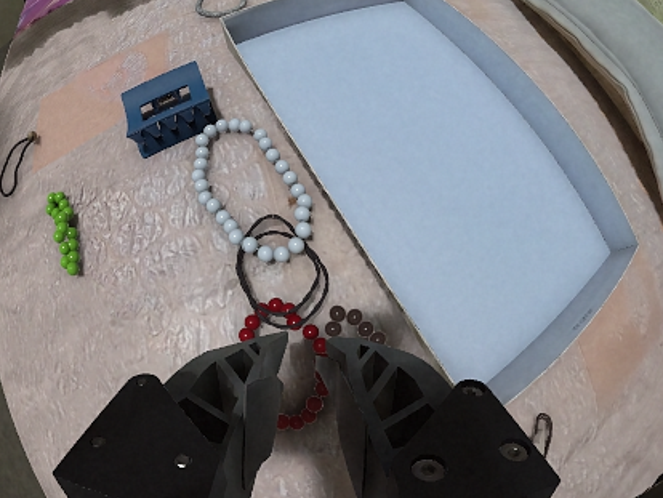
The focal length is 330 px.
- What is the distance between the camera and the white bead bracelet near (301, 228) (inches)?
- It's 7.5 inches away.
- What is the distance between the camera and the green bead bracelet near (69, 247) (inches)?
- It's 7.1 inches away.
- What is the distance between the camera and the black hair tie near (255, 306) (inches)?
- It's 7.1 inches away.
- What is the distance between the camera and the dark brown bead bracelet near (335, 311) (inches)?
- It's 7.2 inches away.
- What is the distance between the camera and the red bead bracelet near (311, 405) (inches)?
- It's 6.5 inches away.
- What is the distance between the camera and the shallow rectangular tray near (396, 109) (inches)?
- It's 9.3 inches away.
